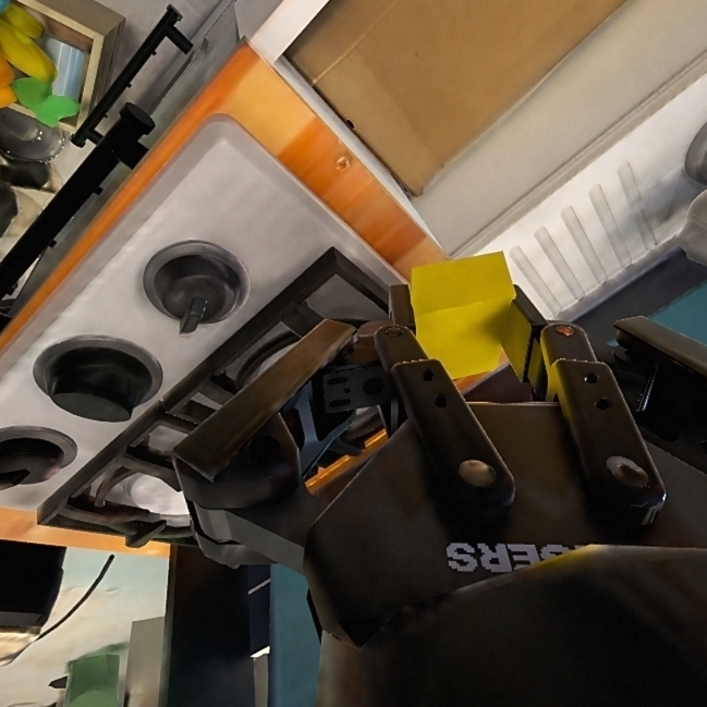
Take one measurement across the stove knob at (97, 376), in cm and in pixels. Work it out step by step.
Real size: about 3.9 cm
Opposite edges: (87, 419), (105, 347)
Size in the image = sqrt((105 - 87)^2 + (419 - 347)^2) = 74 px
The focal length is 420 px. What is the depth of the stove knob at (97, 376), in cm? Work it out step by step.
Depth = focal length * real size / size in the image = 420 * 3.9 / 74 = 22.1 cm
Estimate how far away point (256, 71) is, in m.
0.165
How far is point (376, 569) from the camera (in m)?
0.064
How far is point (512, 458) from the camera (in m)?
0.083
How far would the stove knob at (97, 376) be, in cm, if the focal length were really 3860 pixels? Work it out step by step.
Depth = focal length * real size / size in the image = 3860 * 3.9 / 74 = 203.4 cm
